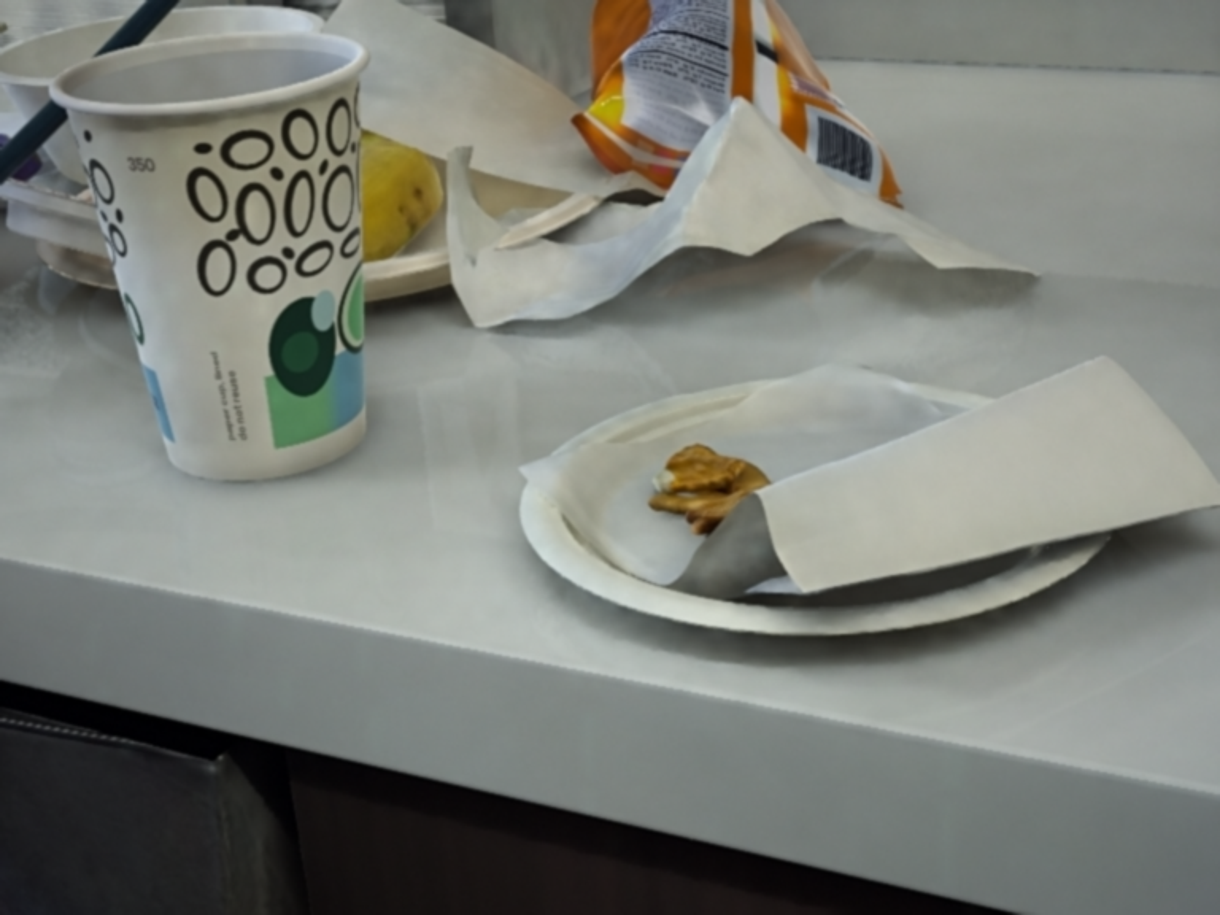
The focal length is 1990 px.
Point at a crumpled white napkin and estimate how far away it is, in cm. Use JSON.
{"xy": [733, 210], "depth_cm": 64.5}
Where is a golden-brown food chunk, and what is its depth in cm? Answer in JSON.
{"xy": [683, 477], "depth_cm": 52.0}
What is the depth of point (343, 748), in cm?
50.8
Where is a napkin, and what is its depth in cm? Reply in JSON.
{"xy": [999, 491], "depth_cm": 45.3}
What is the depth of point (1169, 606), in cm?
46.8
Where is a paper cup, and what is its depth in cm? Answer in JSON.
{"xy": [245, 259], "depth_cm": 54.0}
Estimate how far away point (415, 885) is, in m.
0.531
